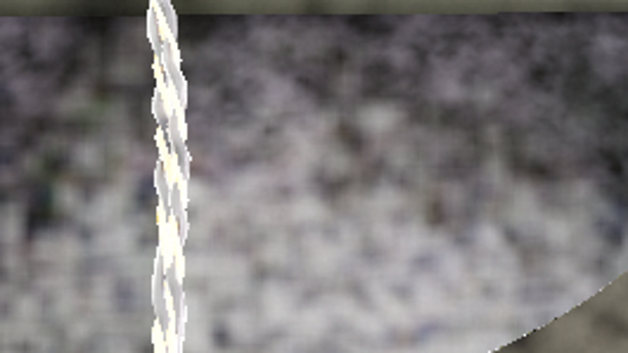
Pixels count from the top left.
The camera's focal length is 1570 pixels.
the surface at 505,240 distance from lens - 34.9 in
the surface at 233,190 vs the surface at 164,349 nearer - the surface at 164,349
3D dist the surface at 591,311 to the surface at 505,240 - 17.5 in
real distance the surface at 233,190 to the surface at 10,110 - 5.7 in
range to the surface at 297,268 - 34.6 in
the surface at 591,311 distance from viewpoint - 17.5 in
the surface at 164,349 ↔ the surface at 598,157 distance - 22.1 in
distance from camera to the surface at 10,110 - 37.3 in
